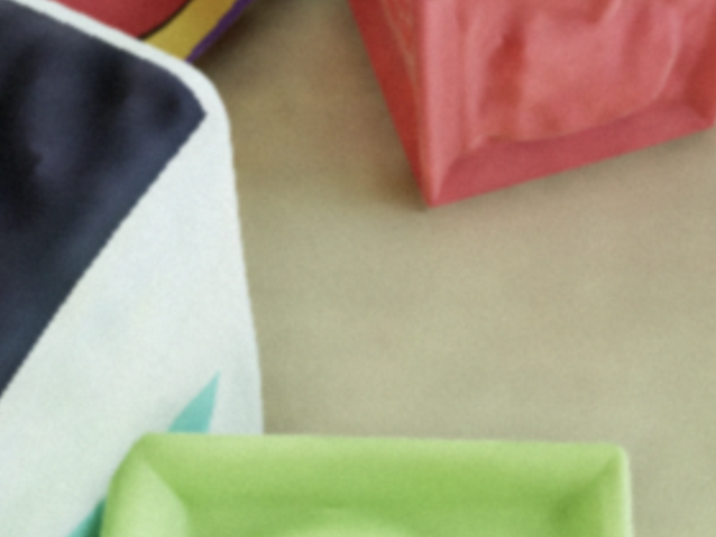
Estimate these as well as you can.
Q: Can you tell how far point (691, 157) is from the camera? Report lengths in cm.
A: 18.6
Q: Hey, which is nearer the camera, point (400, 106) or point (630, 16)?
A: point (630, 16)
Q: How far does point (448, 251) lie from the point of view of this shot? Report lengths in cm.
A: 18.0
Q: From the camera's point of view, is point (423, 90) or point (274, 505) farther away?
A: point (423, 90)
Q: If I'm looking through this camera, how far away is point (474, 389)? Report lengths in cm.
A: 16.7
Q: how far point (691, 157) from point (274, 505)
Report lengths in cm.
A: 11.2
